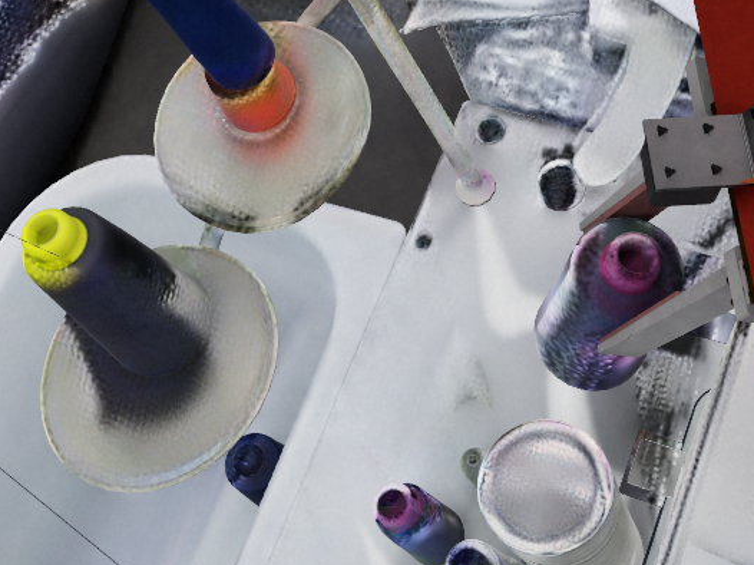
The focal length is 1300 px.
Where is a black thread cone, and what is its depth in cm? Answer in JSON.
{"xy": [144, 286], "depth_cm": 53.2}
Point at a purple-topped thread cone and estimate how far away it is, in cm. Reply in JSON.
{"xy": [419, 524], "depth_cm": 72.2}
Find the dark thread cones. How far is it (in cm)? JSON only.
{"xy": [612, 286], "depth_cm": 52.0}
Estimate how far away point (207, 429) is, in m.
0.562
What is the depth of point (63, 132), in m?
1.691
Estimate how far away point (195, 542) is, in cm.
108.7
